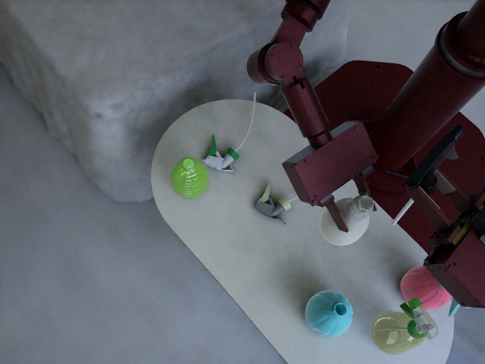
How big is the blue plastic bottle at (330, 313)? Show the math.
Real size ≈ 9.6 cm
Endpoints: (306, 305), (351, 321)
Size in the image = √((351 − 306)² + (321 − 305)²) = 48 px
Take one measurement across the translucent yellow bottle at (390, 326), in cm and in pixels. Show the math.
Real size ≈ 9.0 cm
Endpoints: (381, 312), (407, 350)
Size in the image = √((407 − 381)² + (350 − 312)²) = 46 px
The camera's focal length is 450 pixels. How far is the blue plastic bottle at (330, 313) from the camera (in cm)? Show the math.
Depth = focal length × real size ÷ size in the image = 450 × 9.6 ÷ 48 = 90.0 cm
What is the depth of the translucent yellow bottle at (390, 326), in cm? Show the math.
Depth = focal length × real size ÷ size in the image = 450 × 9.0 ÷ 46 = 88.0 cm
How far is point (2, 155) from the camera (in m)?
1.456
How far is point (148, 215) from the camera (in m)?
1.421
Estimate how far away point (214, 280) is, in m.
1.363
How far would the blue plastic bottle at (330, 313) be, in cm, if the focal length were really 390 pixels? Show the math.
Depth = focal length × real size ÷ size in the image = 390 × 9.6 ÷ 48 = 78.0 cm
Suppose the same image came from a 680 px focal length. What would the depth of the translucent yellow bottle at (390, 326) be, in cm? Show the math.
Depth = focal length × real size ÷ size in the image = 680 × 9.0 ÷ 46 = 133.0 cm
